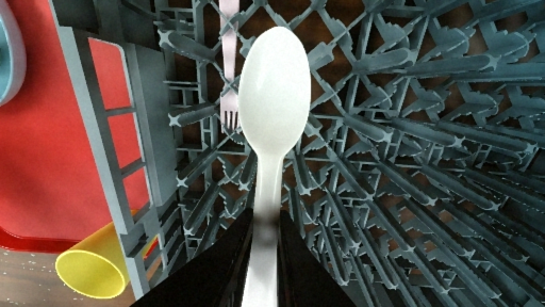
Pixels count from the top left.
What's the range from the camera to the point at (64, 301)? Report lengths in mm. -> 364
Check whether the point at (316, 193) lies at a greater depth than the point at (361, 42). -> yes
Estimate the camera's range to the white utensil @ (229, 69). Report lengths in mm. -> 180
Hey, which is nearer the camera, the point at (48, 83) or the grey dishwasher rack @ (521, 252)? -> grey dishwasher rack @ (521, 252)
The point at (343, 32) vs the point at (329, 188), which is nearer the lens? -> point at (343, 32)
